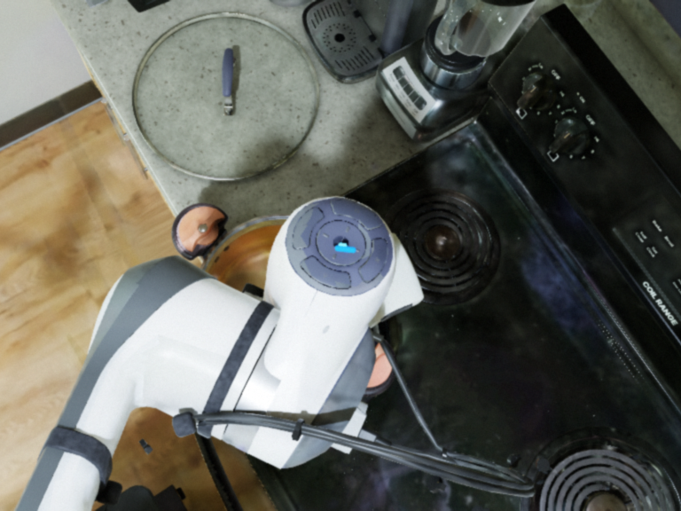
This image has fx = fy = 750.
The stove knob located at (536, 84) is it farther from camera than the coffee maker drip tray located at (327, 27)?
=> No.
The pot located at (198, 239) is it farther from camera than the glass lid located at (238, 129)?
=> No.
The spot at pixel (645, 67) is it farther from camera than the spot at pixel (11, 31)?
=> No.
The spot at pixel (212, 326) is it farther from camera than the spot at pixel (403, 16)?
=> No.
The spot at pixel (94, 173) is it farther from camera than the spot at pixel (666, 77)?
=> Yes.
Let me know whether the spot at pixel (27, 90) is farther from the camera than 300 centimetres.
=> No.
